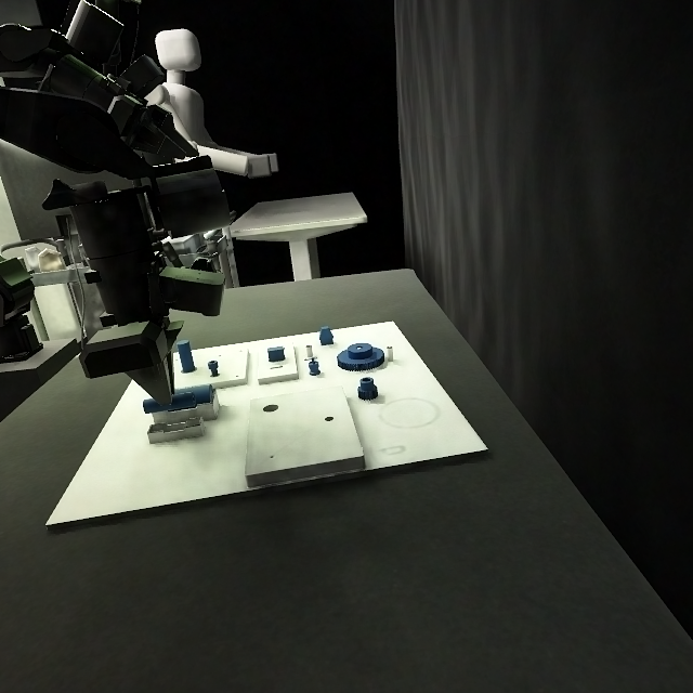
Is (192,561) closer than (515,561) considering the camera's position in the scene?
No

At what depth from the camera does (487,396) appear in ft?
1.88

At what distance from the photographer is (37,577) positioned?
384 mm

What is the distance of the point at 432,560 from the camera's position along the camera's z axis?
360mm

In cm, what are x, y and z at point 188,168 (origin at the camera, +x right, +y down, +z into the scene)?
(-14.3, -16.1, 47.0)

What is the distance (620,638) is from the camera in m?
0.29

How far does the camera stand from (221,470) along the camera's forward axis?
1.572 ft

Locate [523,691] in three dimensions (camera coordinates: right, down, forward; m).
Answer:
(0.092, 0.180, 0.270)

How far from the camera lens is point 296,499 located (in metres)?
0.44

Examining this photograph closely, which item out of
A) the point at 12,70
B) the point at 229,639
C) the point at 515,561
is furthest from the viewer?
the point at 12,70

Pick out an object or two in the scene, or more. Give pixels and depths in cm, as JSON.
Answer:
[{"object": "thin blue cylinder", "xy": [186, 397], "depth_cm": 52.7}, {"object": "table", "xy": [345, 211], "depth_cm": 230.7}]

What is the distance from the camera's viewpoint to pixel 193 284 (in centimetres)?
47.1

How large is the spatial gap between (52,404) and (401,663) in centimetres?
57.2

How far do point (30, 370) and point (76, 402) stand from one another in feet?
0.68

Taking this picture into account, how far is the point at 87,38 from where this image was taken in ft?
2.28

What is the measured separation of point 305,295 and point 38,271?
1.27 m

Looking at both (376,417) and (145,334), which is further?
(376,417)

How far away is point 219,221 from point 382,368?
27.9cm
